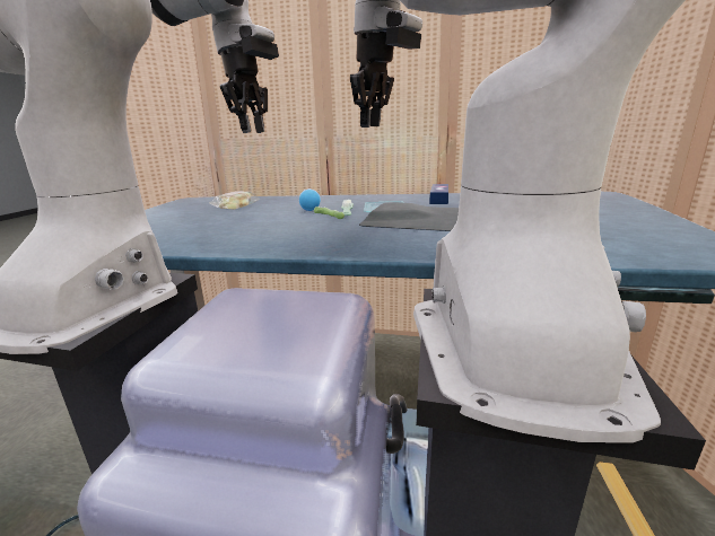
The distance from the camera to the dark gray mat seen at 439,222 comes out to 845 millimeters.
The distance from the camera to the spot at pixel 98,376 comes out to 443 millimeters.
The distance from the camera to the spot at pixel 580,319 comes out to 253 millimeters.
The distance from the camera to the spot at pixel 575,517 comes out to 369 millimeters.
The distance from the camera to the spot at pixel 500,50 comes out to 1269 millimeters.
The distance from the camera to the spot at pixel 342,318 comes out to 367 millimeters.
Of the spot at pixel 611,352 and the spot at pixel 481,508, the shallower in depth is the spot at pixel 611,352.
